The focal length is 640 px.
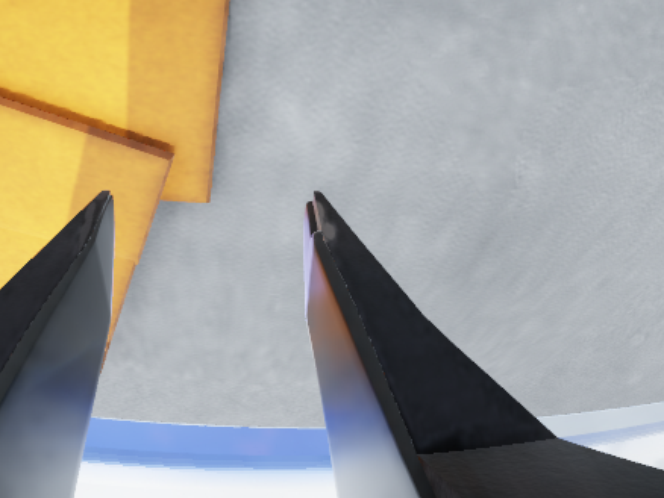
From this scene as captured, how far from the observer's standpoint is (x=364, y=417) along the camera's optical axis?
0.245ft

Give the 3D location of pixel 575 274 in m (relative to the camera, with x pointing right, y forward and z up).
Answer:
(0.095, 0.238, -0.012)

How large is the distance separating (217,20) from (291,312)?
0.112 meters

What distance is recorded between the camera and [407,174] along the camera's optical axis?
0.639ft

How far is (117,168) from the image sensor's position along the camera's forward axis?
16.6 centimetres

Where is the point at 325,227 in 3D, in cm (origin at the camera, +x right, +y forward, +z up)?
(-0.1, 9.8, 0.3)

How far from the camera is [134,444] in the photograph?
0.453 metres

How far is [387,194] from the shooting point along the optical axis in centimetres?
19.8

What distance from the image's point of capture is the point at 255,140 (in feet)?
0.586

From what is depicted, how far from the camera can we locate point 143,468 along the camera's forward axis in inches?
11.26

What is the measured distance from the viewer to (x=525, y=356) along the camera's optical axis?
0.266 meters

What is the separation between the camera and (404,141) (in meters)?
0.187

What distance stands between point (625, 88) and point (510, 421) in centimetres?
15.8

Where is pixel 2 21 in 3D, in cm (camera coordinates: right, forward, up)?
(-8.2, 13.7, 5.6)
